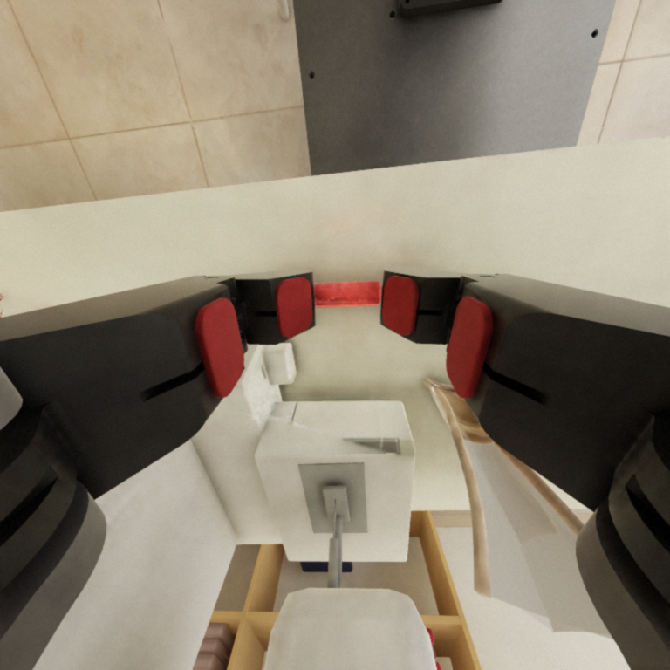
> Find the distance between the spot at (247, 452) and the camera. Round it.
Its depth is about 19 cm.
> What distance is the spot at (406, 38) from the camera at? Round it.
Close to 37 cm.
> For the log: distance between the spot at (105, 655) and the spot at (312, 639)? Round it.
12 cm
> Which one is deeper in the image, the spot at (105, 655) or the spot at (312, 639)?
I'd go with the spot at (105, 655).
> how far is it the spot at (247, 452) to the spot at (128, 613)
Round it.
Estimated: 10 cm.
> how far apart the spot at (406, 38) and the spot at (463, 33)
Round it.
I get 9 cm.
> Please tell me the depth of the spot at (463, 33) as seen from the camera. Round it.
About 36 cm.
